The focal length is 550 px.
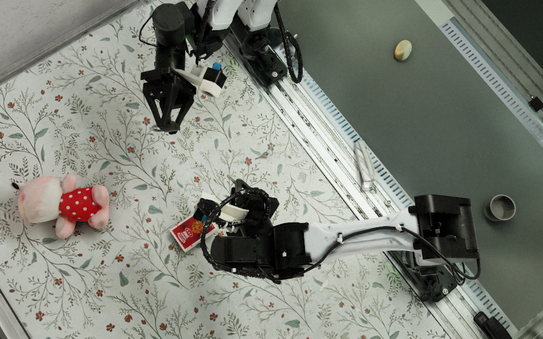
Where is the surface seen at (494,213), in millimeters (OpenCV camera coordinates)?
(507, 101, 1246)

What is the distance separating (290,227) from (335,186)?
397 mm

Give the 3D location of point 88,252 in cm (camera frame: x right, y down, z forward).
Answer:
(-39.0, 17.8, 116.9)

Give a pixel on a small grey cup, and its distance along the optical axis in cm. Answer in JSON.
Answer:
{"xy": [500, 203], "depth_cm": 124.9}

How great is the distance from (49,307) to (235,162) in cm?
49.6

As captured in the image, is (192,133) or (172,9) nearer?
(172,9)

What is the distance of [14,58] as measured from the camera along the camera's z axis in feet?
4.230

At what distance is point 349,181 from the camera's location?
49.22 inches

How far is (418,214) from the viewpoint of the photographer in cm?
77.8

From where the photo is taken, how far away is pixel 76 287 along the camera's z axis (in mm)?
1149

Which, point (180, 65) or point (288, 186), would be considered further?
point (288, 186)

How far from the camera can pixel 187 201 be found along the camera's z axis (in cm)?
121.3

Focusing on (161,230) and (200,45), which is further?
(161,230)

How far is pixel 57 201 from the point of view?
1.124 metres

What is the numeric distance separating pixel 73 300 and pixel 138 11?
68.6 centimetres

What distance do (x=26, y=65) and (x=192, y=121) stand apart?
0.417 m

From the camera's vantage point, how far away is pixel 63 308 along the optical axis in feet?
3.728

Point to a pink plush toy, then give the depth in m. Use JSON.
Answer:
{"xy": [69, 203], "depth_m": 1.128}

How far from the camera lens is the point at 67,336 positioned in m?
1.122

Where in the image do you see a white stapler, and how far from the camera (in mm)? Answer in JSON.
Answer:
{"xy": [367, 185], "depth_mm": 1237}
